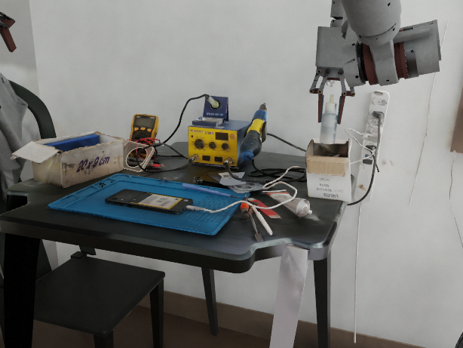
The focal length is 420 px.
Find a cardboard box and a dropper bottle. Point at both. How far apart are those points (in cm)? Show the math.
Cardboard box: at (335, 180), depth ≈ 96.2 cm
Dropper bottle: at (329, 134), depth ≈ 94.5 cm
Difference in the image plane ≈ 10.4 cm
Depth difference = 96.2 − 94.5 = 1.7 cm
Straight-line distance = √(difference in the image plane² + depth difference²) = √(10.4² + 1.7²) = 10.5 cm
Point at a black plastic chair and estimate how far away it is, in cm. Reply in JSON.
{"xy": [87, 288], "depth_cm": 133.3}
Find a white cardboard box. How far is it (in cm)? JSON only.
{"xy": [111, 151], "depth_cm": 104.9}
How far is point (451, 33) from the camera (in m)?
1.15
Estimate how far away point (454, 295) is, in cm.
135.5
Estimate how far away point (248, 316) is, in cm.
161.9
